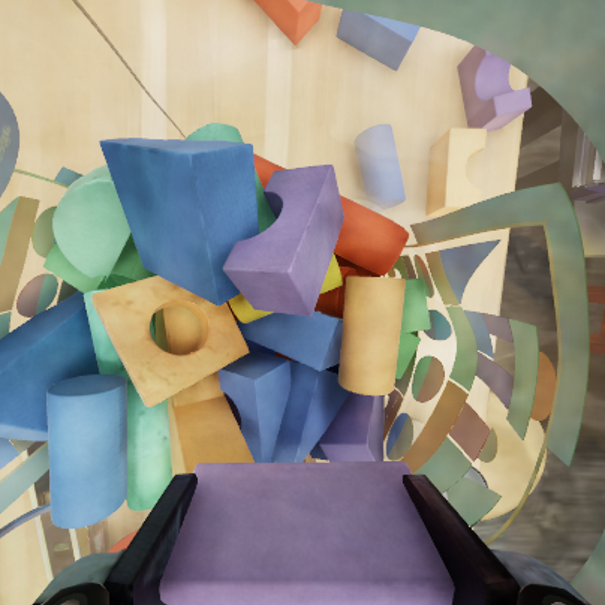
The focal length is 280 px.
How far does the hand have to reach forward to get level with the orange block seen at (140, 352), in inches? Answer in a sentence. Counting only the direction the gripper points, the orange block seen at (140, 352) is ahead of the jaw tips by 2.9 in.
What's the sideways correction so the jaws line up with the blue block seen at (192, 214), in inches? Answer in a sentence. The TCP must translate sideways to align with the blue block seen at (192, 214), by 1.8 in to the left.
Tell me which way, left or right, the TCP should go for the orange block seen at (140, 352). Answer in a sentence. With respect to the fingers, the orange block seen at (140, 352) is located on the left.
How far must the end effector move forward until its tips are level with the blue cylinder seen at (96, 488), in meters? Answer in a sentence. Only counting the approach direction, the blue cylinder seen at (96, 488) is forward of the fingertip plane by 0.058 m.
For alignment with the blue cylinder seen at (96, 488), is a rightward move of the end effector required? nope
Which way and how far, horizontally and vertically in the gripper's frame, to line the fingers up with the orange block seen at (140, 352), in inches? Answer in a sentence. In the gripper's own frame, pointing the fingers straight at the orange block seen at (140, 352) calls for a shift of 3.6 in to the left and 1.4 in up.
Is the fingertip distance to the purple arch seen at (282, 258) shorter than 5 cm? nope
